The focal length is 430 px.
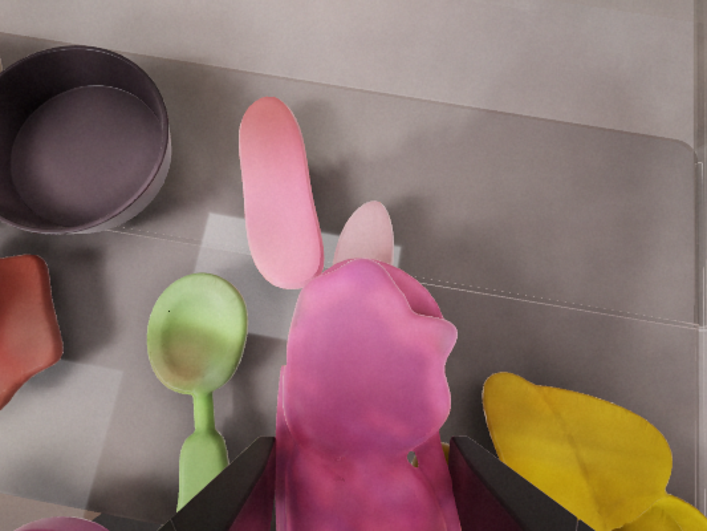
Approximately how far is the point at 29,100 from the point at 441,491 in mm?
184

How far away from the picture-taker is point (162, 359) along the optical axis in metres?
0.133

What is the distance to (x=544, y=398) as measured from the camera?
132mm

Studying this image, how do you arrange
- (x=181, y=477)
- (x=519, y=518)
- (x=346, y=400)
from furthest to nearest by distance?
(x=181, y=477) > (x=346, y=400) > (x=519, y=518)

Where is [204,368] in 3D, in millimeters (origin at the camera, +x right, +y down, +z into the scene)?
(-47, 33, 134)

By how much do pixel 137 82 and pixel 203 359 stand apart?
0.327ft

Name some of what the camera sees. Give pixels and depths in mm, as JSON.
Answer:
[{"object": "dark toy pot", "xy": [44, 173], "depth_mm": 149}, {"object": "pink elongated toy", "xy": [285, 211], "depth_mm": 142}, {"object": "bright pink lumpy toy", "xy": [368, 340], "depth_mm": 101}]

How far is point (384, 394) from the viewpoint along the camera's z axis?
9.8cm

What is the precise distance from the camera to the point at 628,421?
13.2cm

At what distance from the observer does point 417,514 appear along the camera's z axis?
0.304ft

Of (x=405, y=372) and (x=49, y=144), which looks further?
(x=49, y=144)

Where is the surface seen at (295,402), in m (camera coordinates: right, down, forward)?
(-0.014, 0.032, 0.099)

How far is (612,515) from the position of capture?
0.412 ft

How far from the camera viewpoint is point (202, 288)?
13.9 cm

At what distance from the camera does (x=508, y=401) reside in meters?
0.132

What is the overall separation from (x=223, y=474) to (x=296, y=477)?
0.058 feet

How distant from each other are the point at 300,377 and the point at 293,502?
0.087 ft

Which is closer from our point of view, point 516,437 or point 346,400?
point 346,400
